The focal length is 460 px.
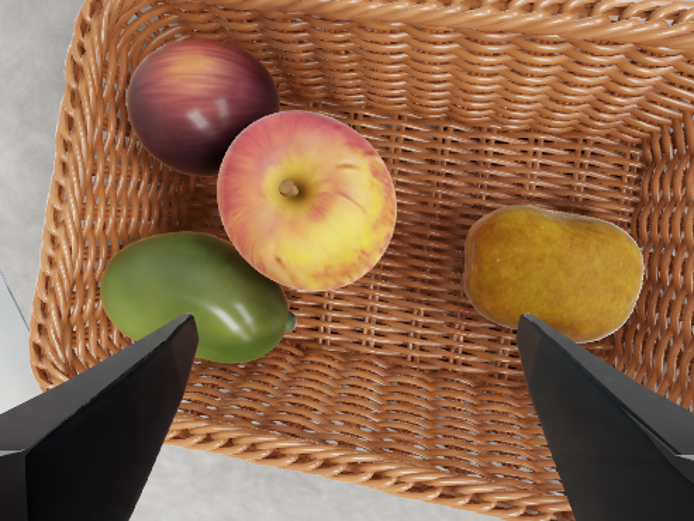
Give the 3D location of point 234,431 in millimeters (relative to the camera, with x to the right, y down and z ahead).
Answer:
(-46, 70, 192)

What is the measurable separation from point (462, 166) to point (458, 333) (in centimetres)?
8.2

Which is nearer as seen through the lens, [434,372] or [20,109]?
[434,372]

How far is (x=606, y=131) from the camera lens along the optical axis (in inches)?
8.25

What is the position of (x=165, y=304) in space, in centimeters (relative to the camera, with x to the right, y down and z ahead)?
(-7.4, 1.8, 19.4)

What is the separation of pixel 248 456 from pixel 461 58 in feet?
0.622

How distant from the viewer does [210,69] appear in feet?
0.624

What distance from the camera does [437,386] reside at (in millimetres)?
221

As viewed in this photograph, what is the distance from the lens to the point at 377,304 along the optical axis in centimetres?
23.2

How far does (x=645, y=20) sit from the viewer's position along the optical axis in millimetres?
163

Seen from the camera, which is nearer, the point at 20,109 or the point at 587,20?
the point at 587,20

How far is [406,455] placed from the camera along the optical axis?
0.611 ft

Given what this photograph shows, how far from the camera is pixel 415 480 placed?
7.00 inches

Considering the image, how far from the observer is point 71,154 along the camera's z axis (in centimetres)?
20.2

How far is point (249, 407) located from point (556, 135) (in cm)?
19.2

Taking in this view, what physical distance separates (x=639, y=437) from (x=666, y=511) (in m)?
0.011

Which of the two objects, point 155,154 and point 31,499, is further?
point 155,154
